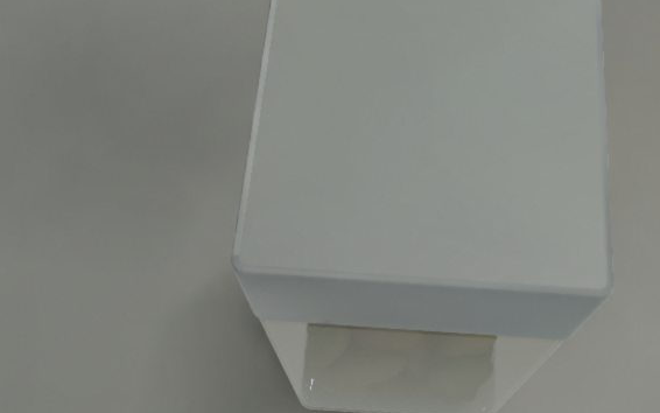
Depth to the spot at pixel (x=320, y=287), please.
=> 12.4 cm.
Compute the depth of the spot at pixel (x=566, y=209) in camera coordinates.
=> 12.2 cm.
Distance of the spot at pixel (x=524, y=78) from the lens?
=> 13.2 cm.
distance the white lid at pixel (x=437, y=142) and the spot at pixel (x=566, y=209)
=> 2.2 cm.
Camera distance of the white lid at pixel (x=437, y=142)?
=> 12.8 cm.
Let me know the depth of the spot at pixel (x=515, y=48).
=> 13.4 cm.
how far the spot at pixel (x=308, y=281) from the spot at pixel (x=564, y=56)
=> 5.7 cm.
